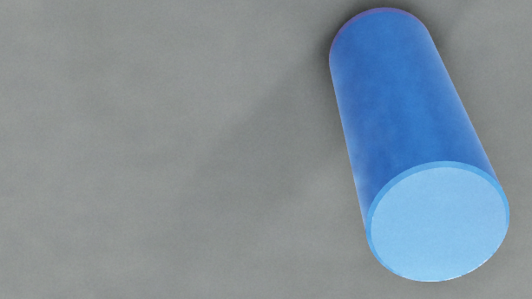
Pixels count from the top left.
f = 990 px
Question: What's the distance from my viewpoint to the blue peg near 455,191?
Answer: 10.9 cm

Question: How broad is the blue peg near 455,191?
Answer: 1.6 cm

